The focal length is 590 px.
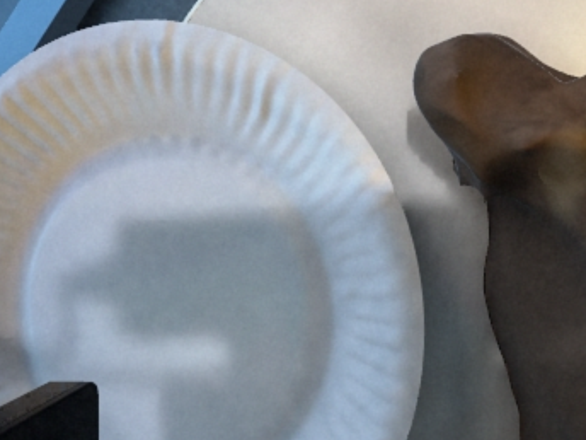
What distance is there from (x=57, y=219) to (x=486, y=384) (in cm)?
19.6

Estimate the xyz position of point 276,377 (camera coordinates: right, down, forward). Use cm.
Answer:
(-0.6, 6.4, 24.0)

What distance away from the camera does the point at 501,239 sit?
0.199 metres

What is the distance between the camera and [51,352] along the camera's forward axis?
0.279 metres

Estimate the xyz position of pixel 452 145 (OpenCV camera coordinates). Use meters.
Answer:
(0.049, -0.023, 0.176)

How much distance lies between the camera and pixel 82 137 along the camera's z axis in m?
0.265

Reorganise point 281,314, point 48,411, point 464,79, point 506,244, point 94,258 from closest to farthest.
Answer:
point 48,411 → point 464,79 → point 506,244 → point 281,314 → point 94,258

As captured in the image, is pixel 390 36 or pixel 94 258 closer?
pixel 390 36

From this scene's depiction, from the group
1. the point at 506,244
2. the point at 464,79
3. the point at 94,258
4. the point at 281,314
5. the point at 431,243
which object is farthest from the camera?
the point at 94,258

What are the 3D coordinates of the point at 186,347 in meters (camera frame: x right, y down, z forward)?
(-0.043, 0.053, 0.254)

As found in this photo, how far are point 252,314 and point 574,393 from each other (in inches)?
5.02

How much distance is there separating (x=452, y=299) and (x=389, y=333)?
0.099 feet

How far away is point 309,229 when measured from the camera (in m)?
0.234

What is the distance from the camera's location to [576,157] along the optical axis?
0.152 metres

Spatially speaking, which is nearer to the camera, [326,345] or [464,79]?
[464,79]

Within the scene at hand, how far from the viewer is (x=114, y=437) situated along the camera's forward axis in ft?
0.881

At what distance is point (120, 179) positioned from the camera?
26.3cm

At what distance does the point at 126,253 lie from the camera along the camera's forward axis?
26.3cm

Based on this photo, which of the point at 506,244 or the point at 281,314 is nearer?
the point at 506,244

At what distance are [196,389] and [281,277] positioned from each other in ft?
0.202

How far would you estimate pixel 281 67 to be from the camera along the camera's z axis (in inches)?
8.56

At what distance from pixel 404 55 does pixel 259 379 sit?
5.53 inches
